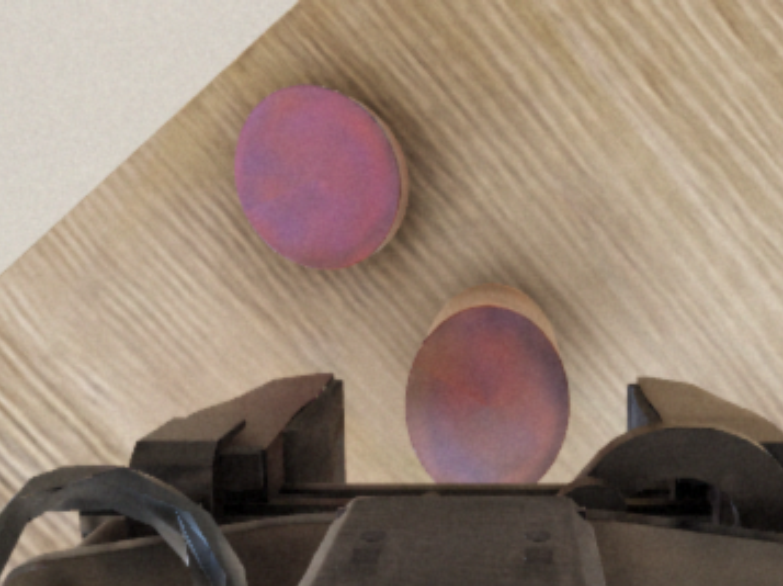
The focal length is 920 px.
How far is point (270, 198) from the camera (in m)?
0.20
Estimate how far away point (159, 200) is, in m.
0.22
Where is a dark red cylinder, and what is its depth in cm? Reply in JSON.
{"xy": [505, 429], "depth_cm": 18.7}
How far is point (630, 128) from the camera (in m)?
0.22
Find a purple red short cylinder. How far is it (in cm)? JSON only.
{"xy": [305, 156], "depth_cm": 20.0}
